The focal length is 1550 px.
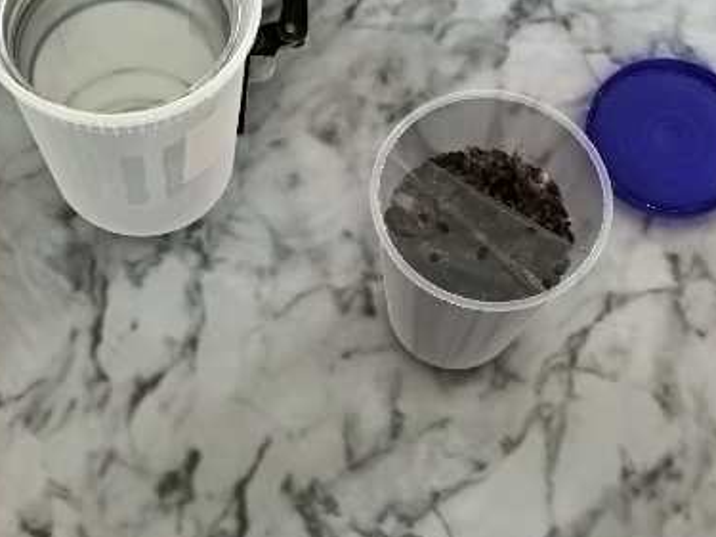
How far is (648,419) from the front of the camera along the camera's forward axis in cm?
72.6

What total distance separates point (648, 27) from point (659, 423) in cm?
21.5

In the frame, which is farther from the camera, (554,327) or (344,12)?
(344,12)

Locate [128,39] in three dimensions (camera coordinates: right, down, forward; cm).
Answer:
(-10.4, -10.4, 70.4)

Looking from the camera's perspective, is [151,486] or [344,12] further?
[344,12]

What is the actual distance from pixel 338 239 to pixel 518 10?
162mm

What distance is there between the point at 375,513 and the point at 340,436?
0.127 feet

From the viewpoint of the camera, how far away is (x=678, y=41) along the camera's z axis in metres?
0.808

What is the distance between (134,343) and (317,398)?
0.293ft

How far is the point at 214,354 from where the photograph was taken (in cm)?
72.1

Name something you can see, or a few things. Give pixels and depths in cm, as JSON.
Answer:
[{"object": "blue lid", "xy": [667, 138], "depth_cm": 78.0}, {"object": "plastic cup", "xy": [489, 272], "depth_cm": 61.7}]

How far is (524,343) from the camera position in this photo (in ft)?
2.414

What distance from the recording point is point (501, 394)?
72.5cm

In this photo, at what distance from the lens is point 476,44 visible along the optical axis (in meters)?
0.798

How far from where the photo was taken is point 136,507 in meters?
0.691

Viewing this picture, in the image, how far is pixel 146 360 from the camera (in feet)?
2.355

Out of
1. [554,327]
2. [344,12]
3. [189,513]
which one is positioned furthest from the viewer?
[344,12]

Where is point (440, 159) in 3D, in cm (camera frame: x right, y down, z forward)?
(3.5, -4.7, 66.9)
